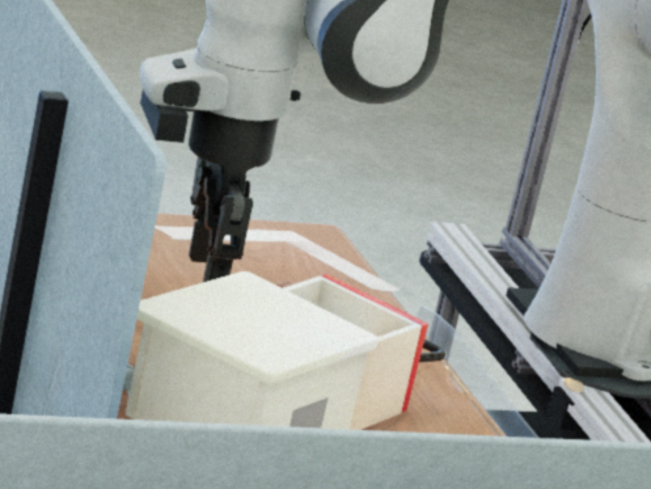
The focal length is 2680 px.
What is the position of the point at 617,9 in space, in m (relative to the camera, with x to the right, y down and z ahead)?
(0.263, -0.212, 2.436)

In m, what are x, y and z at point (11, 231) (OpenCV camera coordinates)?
(-0.275, -0.011, 2.339)

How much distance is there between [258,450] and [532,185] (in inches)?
35.20

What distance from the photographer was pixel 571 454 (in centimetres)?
202.5

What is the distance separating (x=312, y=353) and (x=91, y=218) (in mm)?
212

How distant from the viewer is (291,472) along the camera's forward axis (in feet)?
6.45

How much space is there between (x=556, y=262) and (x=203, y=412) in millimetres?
481

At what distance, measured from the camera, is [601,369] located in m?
2.47

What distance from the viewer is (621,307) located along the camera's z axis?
247.1 cm

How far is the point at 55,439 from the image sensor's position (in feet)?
6.17

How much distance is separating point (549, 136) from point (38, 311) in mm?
706

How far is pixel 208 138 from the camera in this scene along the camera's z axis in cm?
233.6

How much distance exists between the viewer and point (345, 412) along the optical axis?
224.1 centimetres

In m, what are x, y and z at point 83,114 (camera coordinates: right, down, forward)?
(-0.195, -0.104, 2.156)

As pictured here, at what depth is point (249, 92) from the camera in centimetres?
230.8

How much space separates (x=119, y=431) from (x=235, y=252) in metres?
0.47

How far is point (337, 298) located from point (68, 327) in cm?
29.3

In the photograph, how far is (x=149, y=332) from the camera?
2.19 m
